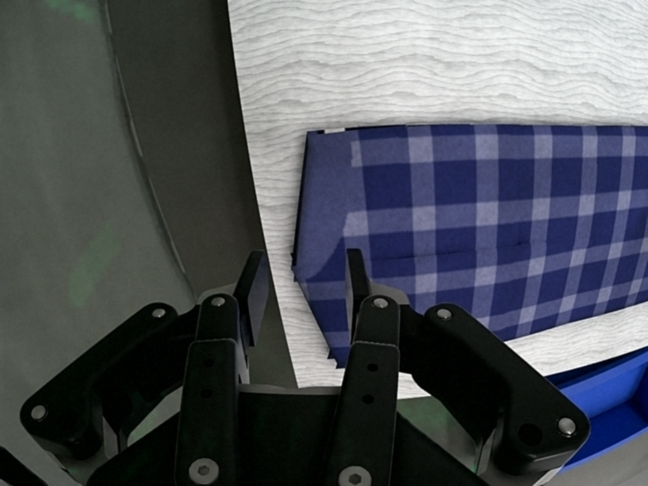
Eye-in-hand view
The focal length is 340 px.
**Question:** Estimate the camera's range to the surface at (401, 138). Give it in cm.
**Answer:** Approx. 17.4 centimeters.

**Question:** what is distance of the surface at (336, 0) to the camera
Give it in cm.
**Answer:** Approx. 15.2 centimeters.

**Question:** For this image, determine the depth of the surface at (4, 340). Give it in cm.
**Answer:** Approx. 12.6 centimeters.

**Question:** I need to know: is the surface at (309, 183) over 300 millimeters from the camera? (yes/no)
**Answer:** No.

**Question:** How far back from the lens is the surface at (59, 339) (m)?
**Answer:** Approx. 0.168 meters.

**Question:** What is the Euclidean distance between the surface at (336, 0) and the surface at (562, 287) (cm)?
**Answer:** Approx. 24.2 centimeters.

